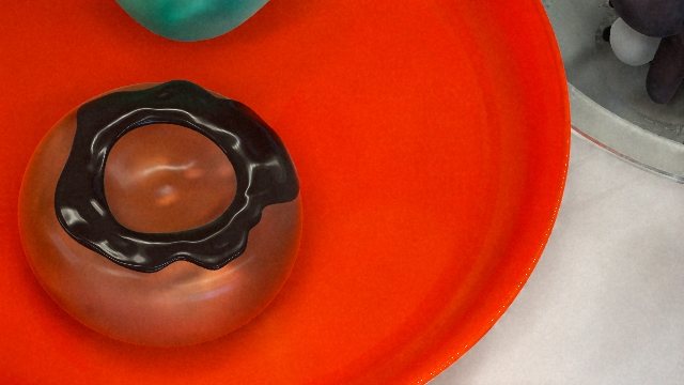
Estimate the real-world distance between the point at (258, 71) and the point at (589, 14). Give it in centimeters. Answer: Between the point at (258, 71) and the point at (589, 14), the distance is 15.9 cm.
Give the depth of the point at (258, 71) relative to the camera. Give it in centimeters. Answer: Seen from the camera, the point at (258, 71) lies at a depth of 45.9 cm.
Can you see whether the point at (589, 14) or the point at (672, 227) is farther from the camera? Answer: Given the point at (589, 14) and the point at (672, 227), the farther one from the lens is the point at (589, 14).
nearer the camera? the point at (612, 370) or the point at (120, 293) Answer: Between the point at (612, 370) and the point at (120, 293), the one more in the foreground is the point at (120, 293).
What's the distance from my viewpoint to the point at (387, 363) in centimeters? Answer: In this image, the depth of the point at (387, 363) is roughly 42.3 cm.
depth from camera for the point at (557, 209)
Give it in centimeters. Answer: The estimated depth of the point at (557, 209) from the camera is 42.9 cm.
